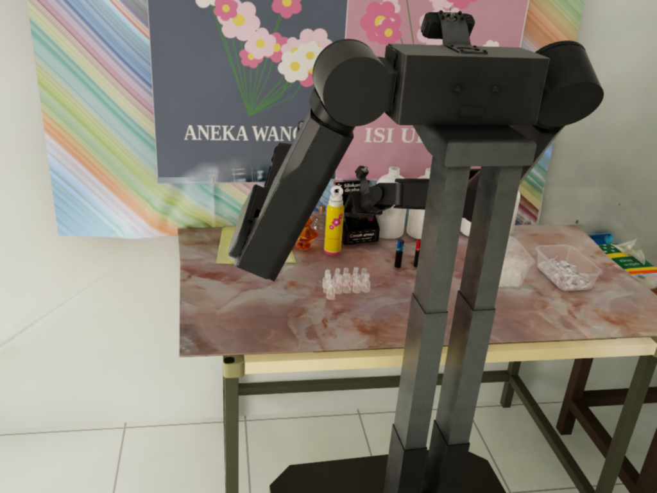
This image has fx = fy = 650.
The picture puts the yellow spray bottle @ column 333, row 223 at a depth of 1.78 metres.
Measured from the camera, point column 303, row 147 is 1.14 metres away.
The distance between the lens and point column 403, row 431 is 1.33 metres.
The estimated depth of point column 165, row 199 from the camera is 1.88 metres.
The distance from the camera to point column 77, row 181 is 1.81 metres.
